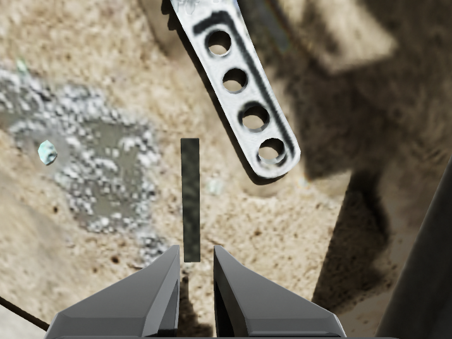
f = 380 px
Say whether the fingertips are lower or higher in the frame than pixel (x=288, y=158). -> The fingertips are lower in the frame.
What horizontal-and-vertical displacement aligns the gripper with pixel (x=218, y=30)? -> Shift 1.1 cm to the right and 8.2 cm up.
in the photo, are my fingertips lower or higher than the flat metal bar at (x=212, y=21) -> The fingertips are lower in the photo.
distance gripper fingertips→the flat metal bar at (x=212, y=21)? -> roughly 11.5 cm
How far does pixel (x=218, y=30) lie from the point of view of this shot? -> Estimated at 18.9 cm.
